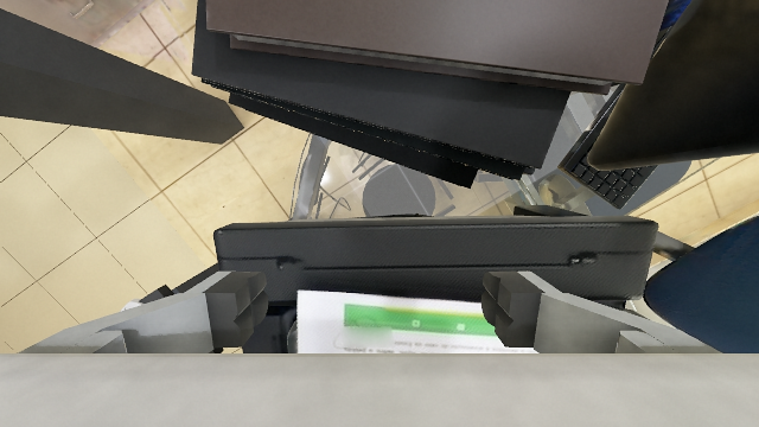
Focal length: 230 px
fingertip proximity winner the surface at 732,69 vs the surface at 488,21 ... The surface at 488,21
tool tip to the black bound folder at 394,99 ... 162 millimeters
Euclidean distance to the surface at 408,89 from fingertips ... 168 millimeters
